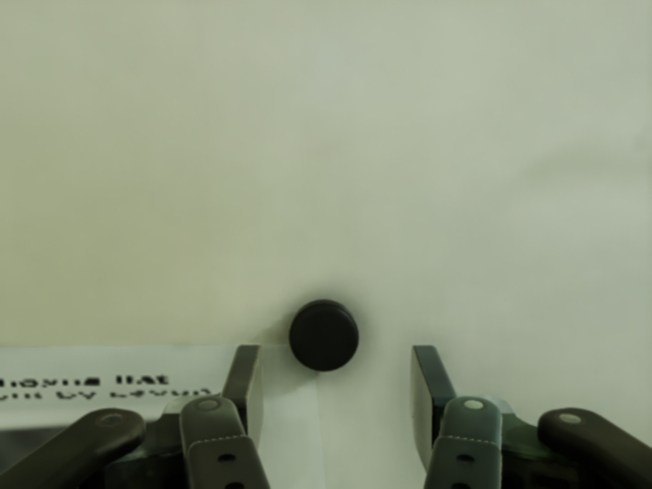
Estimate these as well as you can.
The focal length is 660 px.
pixel 174,168 to the black disc at 322,344 dist ... 69 millimeters.
lens-to-pixel 163,276 distance ... 203 millimeters.
the black disc at 322,344 observed depth ... 200 millimeters.
pixel 319,160 distance from pixel 47,372 ... 110 millimeters.
pixel 174,168 distance from lens ... 195 millimeters.
pixel 318,450 z distance from camera ... 216 millimeters.
